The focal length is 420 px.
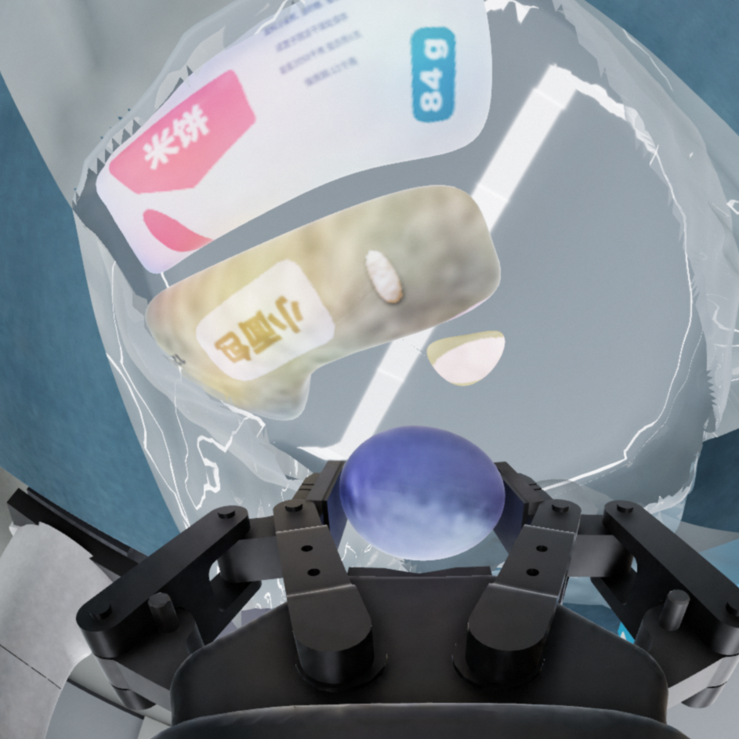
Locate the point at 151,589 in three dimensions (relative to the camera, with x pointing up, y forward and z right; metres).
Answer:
(-0.044, 0.070, -0.046)

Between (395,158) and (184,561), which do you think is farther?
(395,158)

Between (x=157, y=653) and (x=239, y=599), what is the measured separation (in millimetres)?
38

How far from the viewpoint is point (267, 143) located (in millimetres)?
130

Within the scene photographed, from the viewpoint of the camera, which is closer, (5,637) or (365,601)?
(365,601)

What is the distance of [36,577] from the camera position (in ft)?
0.93

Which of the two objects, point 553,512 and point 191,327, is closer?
point 553,512

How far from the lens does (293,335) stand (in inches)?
6.26

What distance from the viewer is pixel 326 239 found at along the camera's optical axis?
0.15 m

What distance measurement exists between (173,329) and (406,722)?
0.583 feet

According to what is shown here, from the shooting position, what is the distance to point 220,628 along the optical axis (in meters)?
0.09

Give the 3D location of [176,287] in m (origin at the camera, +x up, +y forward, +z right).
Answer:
(0.038, 0.173, -0.087)

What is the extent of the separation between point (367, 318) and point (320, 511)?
0.234 ft

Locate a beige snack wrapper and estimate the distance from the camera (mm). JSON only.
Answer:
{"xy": [415, 237], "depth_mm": 138}

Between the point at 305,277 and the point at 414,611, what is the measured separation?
0.12m

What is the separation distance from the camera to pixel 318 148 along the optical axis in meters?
0.13

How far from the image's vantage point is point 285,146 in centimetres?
13.1

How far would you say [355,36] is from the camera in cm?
10.5
